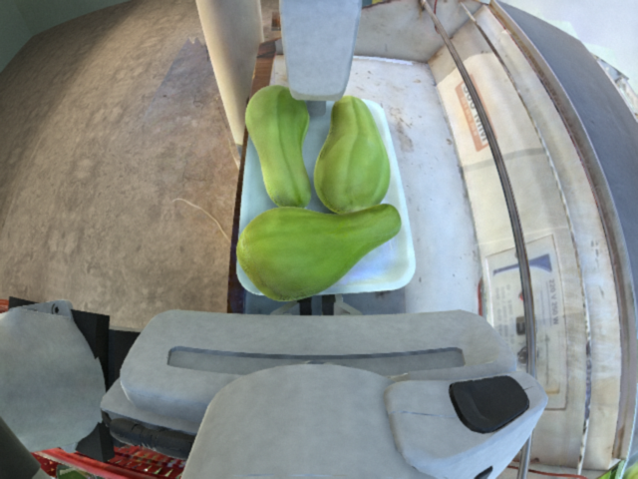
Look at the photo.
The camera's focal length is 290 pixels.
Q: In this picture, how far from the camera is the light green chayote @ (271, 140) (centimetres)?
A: about 21.9 cm
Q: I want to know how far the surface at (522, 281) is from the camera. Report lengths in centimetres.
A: about 15.3 cm
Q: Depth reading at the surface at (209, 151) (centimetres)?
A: about 137.4 cm
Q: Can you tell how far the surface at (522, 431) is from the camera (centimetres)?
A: about 6.5 cm
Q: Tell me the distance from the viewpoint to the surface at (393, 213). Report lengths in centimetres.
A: about 20.4 cm
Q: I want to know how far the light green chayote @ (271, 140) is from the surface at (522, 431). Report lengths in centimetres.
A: about 23.6 cm
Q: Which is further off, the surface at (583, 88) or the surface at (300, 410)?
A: the surface at (583, 88)
